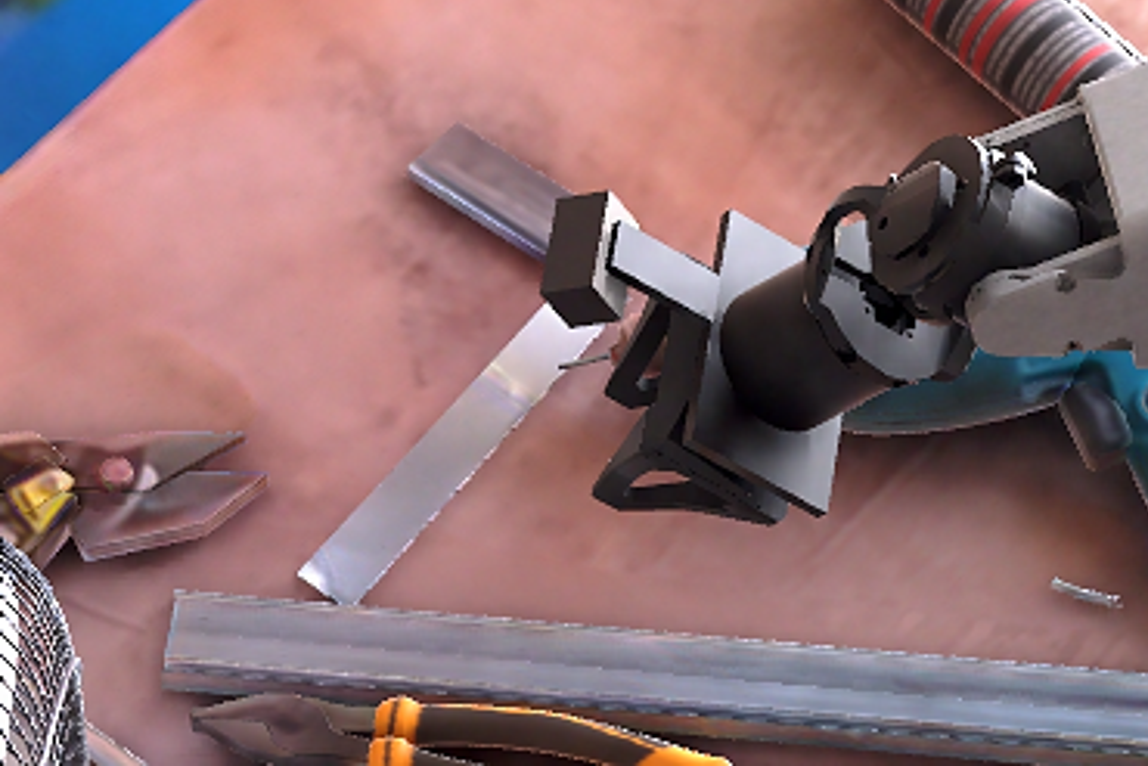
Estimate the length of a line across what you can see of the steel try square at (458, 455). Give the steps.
True span: about 2.7 cm
Edges: (428, 428), (476, 471)
Span in the image = sqrt((476 - 428)^2 + (471 - 428)^2) = 64 px
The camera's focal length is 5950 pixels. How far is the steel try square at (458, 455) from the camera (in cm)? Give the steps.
Depth = focal length * true span / span in the image = 5950 * 2.7 / 64 = 251.0 cm
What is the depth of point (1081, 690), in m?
2.293
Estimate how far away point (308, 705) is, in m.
2.262
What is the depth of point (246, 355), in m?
2.372
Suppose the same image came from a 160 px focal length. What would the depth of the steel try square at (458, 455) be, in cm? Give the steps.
Depth = focal length * true span / span in the image = 160 * 2.7 / 64 = 6.8 cm
